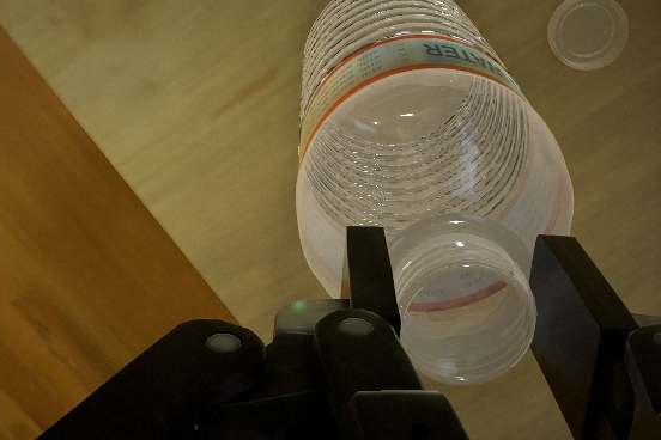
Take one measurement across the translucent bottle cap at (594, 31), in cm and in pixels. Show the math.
Actual size ≈ 3.0 cm
Opposite edges: (547, 31), (628, 31)
Apparent size = 628 - 547 = 81 px
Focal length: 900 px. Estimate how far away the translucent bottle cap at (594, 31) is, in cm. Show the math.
Depth = focal length × actual size / apparent size = 900 × 3.0 / 81 = 33.3 cm
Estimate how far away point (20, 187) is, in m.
1.35
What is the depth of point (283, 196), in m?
0.38
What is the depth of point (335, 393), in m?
0.11
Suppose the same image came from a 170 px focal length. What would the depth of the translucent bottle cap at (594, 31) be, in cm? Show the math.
Depth = focal length × actual size / apparent size = 170 × 3.0 / 81 = 6.3 cm
